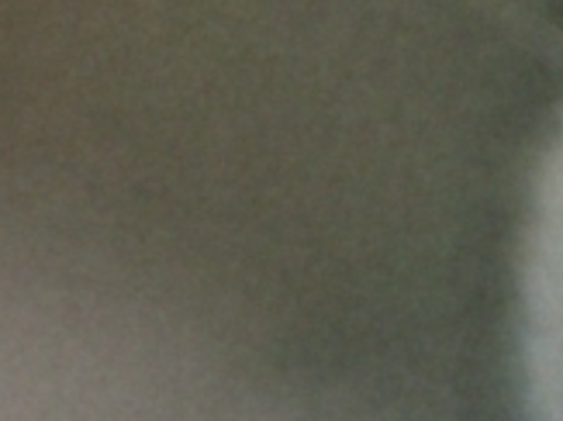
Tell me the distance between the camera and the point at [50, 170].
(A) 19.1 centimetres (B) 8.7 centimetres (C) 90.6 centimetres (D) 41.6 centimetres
(D) 41.6 centimetres
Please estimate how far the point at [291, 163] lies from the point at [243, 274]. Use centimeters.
1.9 centimetres.
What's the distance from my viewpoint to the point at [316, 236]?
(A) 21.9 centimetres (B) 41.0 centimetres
(B) 41.0 centimetres
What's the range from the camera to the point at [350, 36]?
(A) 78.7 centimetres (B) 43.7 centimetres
(B) 43.7 centimetres
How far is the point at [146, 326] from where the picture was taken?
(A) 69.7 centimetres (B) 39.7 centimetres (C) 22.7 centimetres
(B) 39.7 centimetres
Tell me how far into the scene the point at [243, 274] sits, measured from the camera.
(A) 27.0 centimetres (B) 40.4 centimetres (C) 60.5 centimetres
(B) 40.4 centimetres
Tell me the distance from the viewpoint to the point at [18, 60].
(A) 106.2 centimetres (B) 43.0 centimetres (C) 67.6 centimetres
(B) 43.0 centimetres
